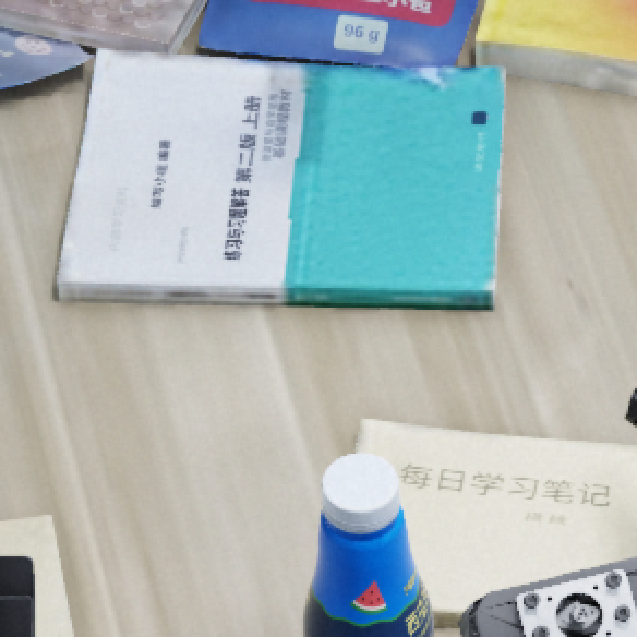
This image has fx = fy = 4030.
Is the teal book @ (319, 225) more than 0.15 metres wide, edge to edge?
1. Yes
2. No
1
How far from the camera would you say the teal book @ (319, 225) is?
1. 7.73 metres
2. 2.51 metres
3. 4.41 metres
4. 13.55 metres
2
